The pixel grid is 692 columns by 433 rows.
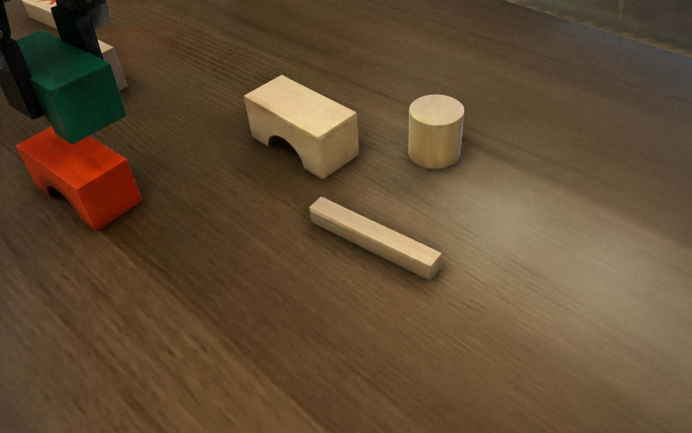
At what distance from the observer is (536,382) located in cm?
24.4

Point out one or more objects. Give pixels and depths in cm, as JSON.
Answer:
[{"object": "wooden brick", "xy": [351, 231], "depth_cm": 29.7}, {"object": "natural wooden arch block", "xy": [329, 140], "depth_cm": 32.7}, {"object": "upright wooden block", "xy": [447, 115], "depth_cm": 32.5}, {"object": "green arch block", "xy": [82, 107], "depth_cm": 28.5}, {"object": "red arch block", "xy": [99, 169], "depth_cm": 31.0}]

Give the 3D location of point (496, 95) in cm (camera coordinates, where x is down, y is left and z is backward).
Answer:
(-7.6, -9.4, -38.9)

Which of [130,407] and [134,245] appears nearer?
[130,407]

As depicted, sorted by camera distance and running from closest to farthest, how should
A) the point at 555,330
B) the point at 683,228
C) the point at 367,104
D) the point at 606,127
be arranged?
1. the point at 555,330
2. the point at 683,228
3. the point at 606,127
4. the point at 367,104

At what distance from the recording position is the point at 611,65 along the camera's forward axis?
1.333 ft

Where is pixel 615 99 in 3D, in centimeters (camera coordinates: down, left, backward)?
(-7.1, -16.4, -37.9)

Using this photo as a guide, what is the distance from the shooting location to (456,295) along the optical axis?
0.277 meters

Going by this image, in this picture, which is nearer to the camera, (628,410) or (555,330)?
(628,410)

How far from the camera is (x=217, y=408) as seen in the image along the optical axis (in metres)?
0.244

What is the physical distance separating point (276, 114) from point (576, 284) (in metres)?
0.174

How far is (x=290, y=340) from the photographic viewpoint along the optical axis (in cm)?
26.5

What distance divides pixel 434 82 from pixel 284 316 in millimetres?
202

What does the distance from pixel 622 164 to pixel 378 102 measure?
147 millimetres

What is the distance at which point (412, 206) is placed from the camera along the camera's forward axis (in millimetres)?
321

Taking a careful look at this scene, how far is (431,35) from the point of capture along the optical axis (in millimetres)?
449

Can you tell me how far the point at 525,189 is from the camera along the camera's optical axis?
12.78 inches

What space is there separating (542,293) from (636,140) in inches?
5.13
